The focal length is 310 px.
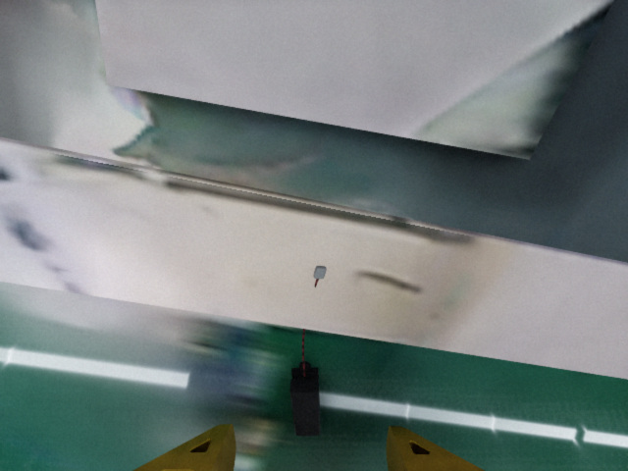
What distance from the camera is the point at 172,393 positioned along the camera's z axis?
0.12 meters

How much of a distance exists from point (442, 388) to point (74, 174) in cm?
12.7

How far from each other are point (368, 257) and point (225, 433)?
7.1 centimetres

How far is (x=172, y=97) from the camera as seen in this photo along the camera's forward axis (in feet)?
0.20

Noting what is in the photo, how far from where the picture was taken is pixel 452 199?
7.1cm

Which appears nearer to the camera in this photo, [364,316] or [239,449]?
[364,316]

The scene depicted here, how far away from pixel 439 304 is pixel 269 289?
0.04 meters

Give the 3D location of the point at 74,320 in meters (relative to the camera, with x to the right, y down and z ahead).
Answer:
(-0.074, 0.026, 0.096)

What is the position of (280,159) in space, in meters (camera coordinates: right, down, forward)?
(-0.007, -0.016, 0.066)

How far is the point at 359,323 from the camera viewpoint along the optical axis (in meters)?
0.09

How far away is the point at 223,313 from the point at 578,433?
151mm

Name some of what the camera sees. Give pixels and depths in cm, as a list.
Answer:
- white conveyor rail (137, 257): 7.6 cm
- black component (310, 417): 10.5 cm

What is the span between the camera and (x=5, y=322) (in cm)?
9.7

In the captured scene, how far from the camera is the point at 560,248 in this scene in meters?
0.08

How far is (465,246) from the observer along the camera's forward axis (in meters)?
0.07

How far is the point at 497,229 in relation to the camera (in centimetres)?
7.5

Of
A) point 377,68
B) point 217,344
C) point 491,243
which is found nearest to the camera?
point 377,68

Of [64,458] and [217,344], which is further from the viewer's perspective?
[64,458]
